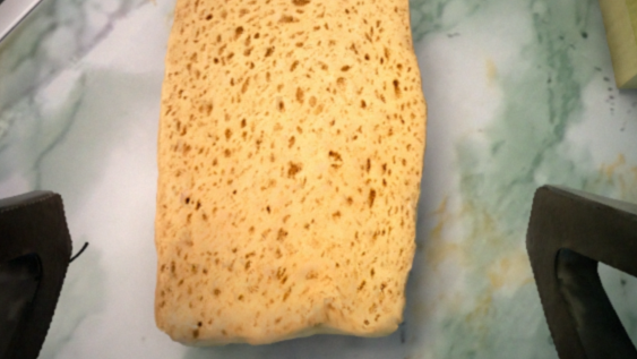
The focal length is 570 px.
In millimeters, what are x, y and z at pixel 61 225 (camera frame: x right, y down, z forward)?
(-48, 9, 105)

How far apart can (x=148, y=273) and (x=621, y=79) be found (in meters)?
0.159

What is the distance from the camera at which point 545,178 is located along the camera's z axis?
7.00 inches

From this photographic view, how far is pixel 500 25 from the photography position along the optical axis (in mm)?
193

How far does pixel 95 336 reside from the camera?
0.162 metres

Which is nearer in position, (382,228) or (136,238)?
(382,228)

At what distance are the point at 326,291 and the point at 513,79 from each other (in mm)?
101

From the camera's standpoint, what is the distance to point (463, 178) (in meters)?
0.177

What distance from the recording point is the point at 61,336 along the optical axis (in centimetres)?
16.2

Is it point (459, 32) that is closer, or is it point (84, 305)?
point (84, 305)

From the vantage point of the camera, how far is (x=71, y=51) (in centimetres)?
18.8

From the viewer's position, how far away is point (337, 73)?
15.3 centimetres

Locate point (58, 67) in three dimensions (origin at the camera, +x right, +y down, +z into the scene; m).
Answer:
(-0.086, -0.037, 0.186)

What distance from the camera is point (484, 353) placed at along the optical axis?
6.40 inches

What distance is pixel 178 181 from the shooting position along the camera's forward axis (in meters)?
0.141

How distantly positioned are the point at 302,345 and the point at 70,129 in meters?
0.099

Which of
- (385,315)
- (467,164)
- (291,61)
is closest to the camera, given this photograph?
(385,315)

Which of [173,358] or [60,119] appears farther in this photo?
[60,119]

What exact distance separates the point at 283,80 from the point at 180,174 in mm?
37

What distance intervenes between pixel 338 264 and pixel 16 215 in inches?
2.86

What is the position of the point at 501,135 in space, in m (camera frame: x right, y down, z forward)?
(0.058, -0.014, 0.182)

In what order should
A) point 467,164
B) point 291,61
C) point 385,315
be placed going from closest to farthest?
1. point 385,315
2. point 291,61
3. point 467,164

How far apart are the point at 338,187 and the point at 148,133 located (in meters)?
0.071
